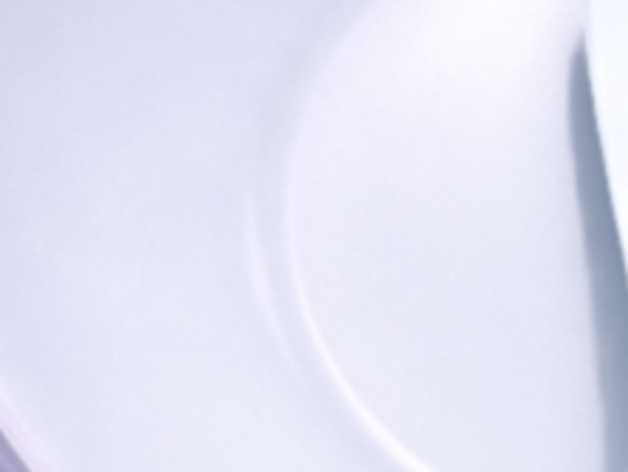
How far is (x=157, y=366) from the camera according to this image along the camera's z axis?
0.847ft

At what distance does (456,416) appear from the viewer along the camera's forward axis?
0.880ft

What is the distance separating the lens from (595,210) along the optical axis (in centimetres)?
27.6

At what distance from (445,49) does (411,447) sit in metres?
0.048

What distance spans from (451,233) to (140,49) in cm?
4.0

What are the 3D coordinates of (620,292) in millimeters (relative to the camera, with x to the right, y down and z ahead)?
(35, 6, 272)

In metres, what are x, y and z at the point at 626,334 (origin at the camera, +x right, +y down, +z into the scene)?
(0.035, 0.011, 0.270)

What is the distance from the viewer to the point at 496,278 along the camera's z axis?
273 millimetres

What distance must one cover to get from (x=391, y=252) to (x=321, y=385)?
0.018 m

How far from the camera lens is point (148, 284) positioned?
0.263 m

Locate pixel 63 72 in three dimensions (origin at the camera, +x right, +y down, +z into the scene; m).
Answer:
(-0.027, -0.017, 0.263)

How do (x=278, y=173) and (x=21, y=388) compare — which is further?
(x=278, y=173)

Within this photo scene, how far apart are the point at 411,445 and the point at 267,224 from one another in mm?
31

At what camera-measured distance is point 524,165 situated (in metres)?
0.278

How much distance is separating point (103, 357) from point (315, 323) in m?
0.030

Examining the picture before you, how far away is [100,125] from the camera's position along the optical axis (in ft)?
0.871

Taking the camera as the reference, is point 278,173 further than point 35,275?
Yes

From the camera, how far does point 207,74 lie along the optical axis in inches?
10.91

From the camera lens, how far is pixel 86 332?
0.828ft
